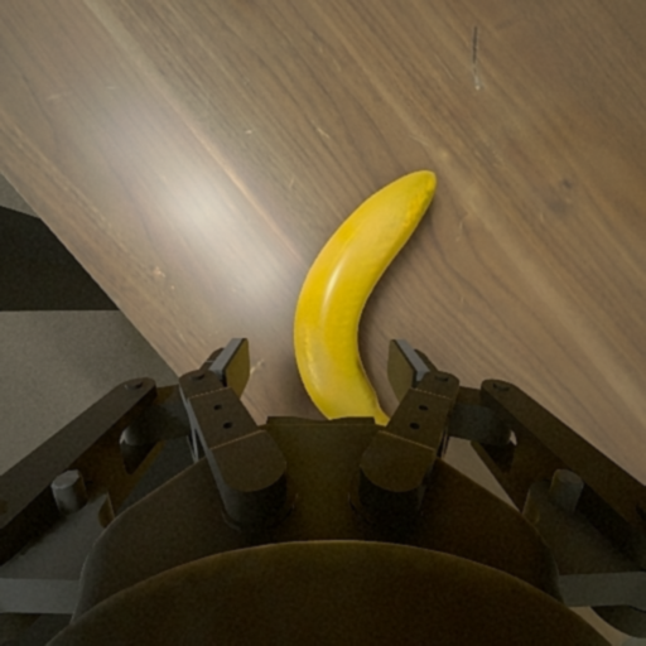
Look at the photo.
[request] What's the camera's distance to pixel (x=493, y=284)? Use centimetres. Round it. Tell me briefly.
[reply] Around 20 centimeters.
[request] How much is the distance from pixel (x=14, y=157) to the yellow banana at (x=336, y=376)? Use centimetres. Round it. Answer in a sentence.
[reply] They're about 24 centimeters apart.
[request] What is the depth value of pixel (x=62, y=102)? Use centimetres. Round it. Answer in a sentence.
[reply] It's 19 centimeters away.
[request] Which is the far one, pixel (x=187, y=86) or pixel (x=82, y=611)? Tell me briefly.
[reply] Looks like pixel (x=187, y=86).
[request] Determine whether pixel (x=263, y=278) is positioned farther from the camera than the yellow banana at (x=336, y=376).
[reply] yes
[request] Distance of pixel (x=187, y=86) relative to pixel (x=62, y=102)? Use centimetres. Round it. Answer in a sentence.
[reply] They're about 8 centimeters apart.
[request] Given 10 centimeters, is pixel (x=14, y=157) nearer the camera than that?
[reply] no
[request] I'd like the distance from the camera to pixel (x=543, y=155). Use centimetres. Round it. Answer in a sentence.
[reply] I'd say 19 centimeters.
